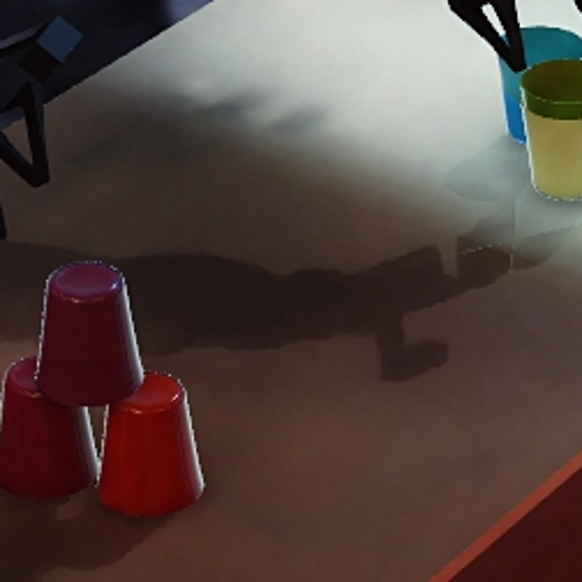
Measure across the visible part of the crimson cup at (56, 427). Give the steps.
Physical span: about 6.4 cm
Endpoints: (0, 427), (90, 427)
Span in pixels = 90 - 0 = 90 px
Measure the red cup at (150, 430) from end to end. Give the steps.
Physical span: about 10.1 cm
Endpoints: (150, 372), (150, 516)
Span in pixels = 516 - 372 = 144 px
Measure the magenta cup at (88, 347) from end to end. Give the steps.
Physical span: about 10.1 cm
Endpoints: (88, 261), (88, 405)
Span in pixels = 405 - 261 = 144 px
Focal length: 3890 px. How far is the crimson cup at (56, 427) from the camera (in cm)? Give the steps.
Depth = focal length * physical span / span in pixels = 3890 * 6.4 / 90 = 276.6 cm
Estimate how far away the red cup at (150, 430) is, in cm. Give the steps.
Depth = focal length * physical span / span in pixels = 3890 * 10.1 / 144 = 272.8 cm
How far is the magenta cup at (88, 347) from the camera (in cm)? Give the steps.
Depth = focal length * physical span / span in pixels = 3890 * 10.1 / 144 = 272.8 cm
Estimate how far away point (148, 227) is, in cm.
312.3
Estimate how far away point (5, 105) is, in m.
2.68
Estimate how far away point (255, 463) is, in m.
2.81
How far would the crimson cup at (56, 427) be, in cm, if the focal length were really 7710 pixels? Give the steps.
Depth = focal length * physical span / span in pixels = 7710 * 6.4 / 90 = 548.3 cm
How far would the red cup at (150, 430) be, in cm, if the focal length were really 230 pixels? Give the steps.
Depth = focal length * physical span / span in pixels = 230 * 10.1 / 144 = 16.1 cm
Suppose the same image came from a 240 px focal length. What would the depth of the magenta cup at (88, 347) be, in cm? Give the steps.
Depth = focal length * physical span / span in pixels = 240 * 10.1 / 144 = 16.8 cm
